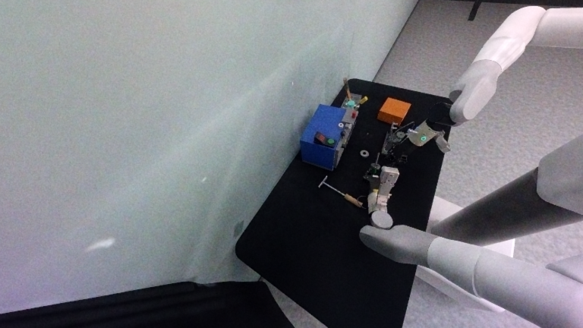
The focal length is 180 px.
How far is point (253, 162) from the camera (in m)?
0.626
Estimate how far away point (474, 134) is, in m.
1.699
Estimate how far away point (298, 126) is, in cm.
83.6
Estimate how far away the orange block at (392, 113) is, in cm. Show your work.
Physical size ≈ 12.9 cm
Edge pixels: (389, 123), (397, 100)
Size in the image = sqrt((397 - 389)^2 + (123 - 100)^2) = 24 px
Depth = focal length * physical size / size in the image = 180 * 12.9 / 24 = 96.8 cm
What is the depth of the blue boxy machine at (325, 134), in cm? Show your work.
Physical size ≈ 28.0 cm
Edge pixels: (313, 165), (337, 107)
Size in the image = sqrt((337 - 313)^2 + (165 - 107)^2) = 63 px
Depth = focal length * physical size / size in the image = 180 * 28.0 / 63 = 80.0 cm
